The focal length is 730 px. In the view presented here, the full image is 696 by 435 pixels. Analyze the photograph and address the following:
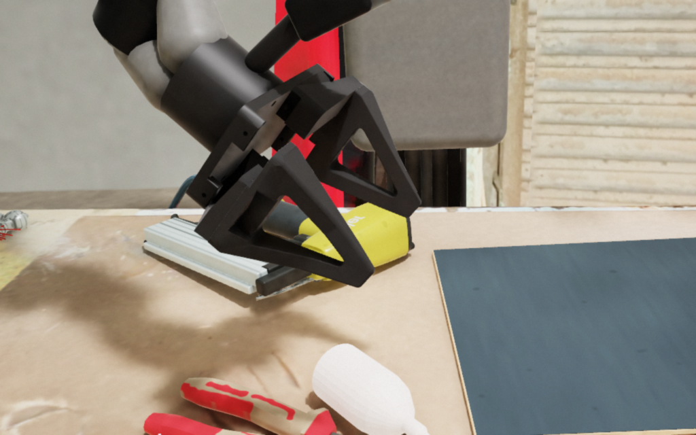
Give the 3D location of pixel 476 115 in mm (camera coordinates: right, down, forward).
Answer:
(134, -106, 762)

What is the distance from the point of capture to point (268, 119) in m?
0.398

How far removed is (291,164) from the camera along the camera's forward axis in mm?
344

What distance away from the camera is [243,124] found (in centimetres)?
35.6

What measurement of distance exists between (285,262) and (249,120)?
0.244ft

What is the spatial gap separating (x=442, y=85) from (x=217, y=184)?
16.76 inches

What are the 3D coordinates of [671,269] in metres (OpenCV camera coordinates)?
(0.269, 0.043, 0.610)

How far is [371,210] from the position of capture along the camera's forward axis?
0.648 m

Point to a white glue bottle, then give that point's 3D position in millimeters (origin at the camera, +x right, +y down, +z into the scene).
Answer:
(361, 399), at (8, 107, 431)

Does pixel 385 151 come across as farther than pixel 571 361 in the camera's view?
No

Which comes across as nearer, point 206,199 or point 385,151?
point 206,199

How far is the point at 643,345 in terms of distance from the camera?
1.676 ft

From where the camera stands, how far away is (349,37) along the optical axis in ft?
2.448

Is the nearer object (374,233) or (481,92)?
(374,233)

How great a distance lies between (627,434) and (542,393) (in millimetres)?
57

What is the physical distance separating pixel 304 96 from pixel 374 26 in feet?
1.198

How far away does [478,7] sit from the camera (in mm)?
719

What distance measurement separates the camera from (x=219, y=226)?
36.4 centimetres

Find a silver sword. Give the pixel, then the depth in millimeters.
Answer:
(18, 223), 773 millimeters

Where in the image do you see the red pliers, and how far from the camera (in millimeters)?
(240,405), 461 millimeters
